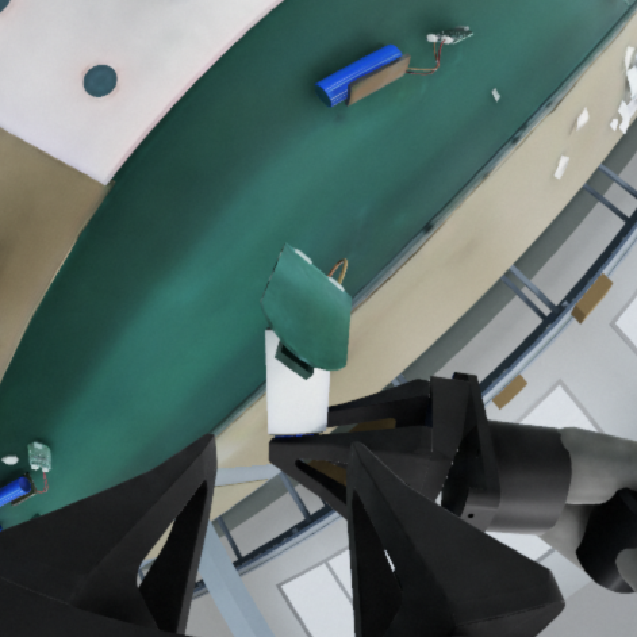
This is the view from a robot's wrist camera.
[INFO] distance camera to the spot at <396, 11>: 218 mm
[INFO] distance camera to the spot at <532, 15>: 276 mm
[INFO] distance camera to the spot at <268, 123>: 240 mm
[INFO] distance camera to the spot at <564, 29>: 313 mm
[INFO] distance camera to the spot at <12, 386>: 258 mm
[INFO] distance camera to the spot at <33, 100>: 132 mm
